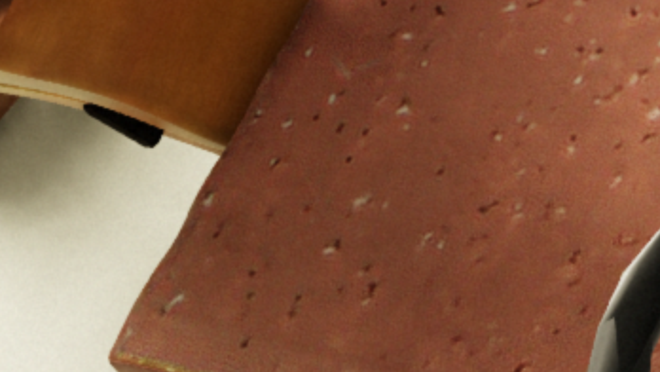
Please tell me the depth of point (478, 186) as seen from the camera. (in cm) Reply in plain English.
Roughly 55.4 cm from the viewpoint.
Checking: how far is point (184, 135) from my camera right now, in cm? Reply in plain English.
Looks like 59.2 cm.
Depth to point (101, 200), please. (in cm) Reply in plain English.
It's about 66.8 cm away.
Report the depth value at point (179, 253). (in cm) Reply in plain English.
I'd estimate 57.7 cm.
